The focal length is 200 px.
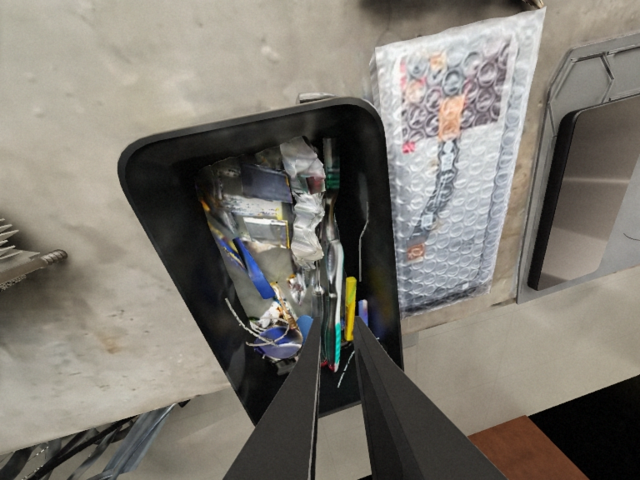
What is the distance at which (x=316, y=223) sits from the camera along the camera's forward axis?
0.122 meters

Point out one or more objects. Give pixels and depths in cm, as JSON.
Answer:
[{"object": "silver heat sink", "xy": [19, 258], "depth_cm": 10.6}, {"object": "crumpled silvery wrapper", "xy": [309, 174], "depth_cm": 11.0}, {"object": "black smartphone", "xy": [613, 139], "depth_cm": 15.3}]

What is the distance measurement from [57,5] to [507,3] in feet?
0.775

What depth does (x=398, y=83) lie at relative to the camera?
10.1 centimetres

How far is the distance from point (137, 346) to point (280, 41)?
0.229 metres

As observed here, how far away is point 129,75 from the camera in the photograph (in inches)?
3.94

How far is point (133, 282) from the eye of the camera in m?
0.136

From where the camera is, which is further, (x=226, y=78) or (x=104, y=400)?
(x=104, y=400)

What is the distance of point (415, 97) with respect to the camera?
0.104 meters

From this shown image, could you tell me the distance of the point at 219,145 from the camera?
9.0 centimetres

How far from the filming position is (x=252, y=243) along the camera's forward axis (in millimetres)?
134

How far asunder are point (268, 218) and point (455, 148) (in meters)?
0.123

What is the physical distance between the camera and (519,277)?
0.664 feet

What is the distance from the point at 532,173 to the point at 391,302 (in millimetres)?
168

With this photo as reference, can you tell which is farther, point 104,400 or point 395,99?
point 104,400

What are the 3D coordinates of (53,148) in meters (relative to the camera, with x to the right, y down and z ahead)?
(-0.141, -0.048, 0.104)

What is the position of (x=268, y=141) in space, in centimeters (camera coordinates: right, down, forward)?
(-2.7, -5.1, 10.2)

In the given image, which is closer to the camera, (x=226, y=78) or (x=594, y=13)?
(x=226, y=78)
